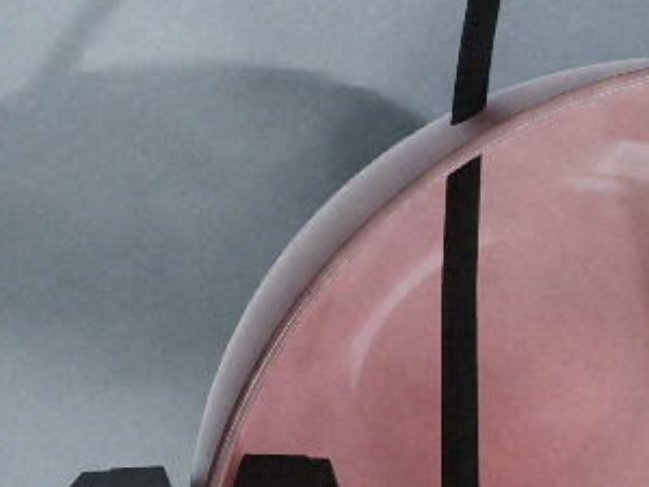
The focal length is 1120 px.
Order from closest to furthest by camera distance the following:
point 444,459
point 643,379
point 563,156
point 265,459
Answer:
point 444,459 → point 265,459 → point 563,156 → point 643,379

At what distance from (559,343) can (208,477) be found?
0.293 feet

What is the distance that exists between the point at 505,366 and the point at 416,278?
0.03 m

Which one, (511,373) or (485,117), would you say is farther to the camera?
(511,373)

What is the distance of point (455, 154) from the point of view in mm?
128

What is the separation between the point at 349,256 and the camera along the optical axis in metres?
0.13

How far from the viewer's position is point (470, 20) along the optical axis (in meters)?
0.14

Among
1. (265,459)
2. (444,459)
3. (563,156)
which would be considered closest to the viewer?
(444,459)

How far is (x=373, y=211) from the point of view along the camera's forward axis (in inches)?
5.06

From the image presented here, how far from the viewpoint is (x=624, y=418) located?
21.0 centimetres

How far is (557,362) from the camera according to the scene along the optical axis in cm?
20.2

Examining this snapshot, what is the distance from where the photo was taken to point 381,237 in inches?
7.03

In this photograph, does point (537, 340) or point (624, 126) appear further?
point (537, 340)

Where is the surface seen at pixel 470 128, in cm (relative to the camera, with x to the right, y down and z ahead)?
(1.7, -1.3, 13.2)

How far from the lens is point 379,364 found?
0.19 meters

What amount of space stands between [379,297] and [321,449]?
1.10 inches

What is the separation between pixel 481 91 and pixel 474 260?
0.071ft

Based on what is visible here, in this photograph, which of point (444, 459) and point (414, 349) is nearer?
point (444, 459)

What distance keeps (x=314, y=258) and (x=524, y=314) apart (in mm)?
75

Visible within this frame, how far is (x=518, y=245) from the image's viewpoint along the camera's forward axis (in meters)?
0.19

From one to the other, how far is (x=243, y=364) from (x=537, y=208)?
7.5cm

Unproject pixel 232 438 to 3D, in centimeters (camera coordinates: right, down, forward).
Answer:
(-1.1, 2.3, 13.0)

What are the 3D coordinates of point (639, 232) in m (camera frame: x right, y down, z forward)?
(0.054, -0.002, 0.195)
